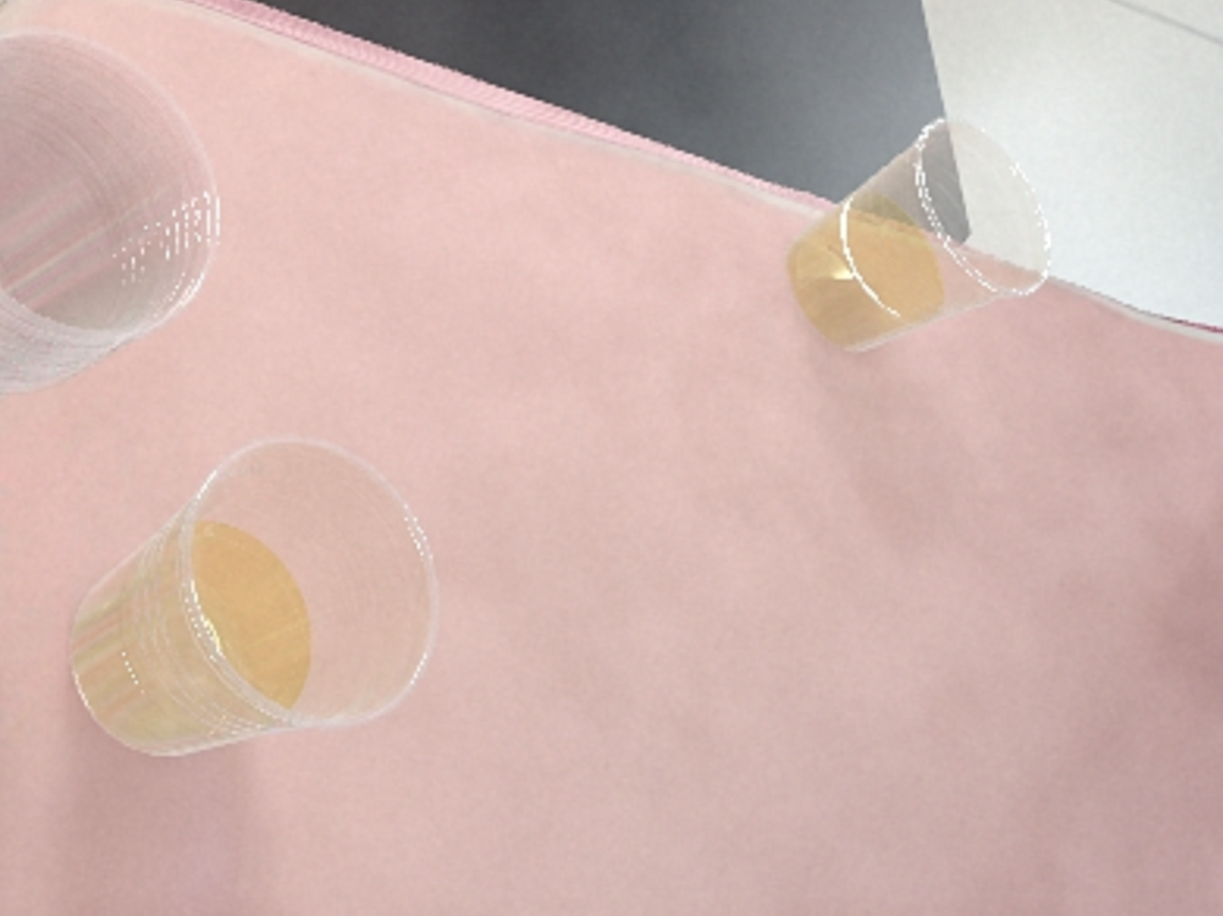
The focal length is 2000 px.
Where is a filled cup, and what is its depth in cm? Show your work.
Location: (321, 600)
Edges: (141, 749), (398, 492)
Apparent span = sqrt((398 - 141)^2 + (749 - 492)^2) = 363 px
True span ≈ 8.6 cm
Distance = focal length * true span / apparent span = 2000 * 8.6 / 363 = 47.4 cm
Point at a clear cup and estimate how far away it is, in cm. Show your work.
Location: (967, 208)
Edges: (784, 274), (1031, 190)
Apparent span = sqrt((1031 - 784)^2 + (274 - 190)^2) = 261 px
True span ≈ 9.0 cm
Distance = focal length * true span / apparent span = 2000 * 9.0 / 261 = 69.0 cm
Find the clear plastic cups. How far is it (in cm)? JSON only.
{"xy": [111, 145], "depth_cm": 42.9}
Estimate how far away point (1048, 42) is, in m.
1.794
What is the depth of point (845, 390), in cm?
70.3
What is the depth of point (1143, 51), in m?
1.895
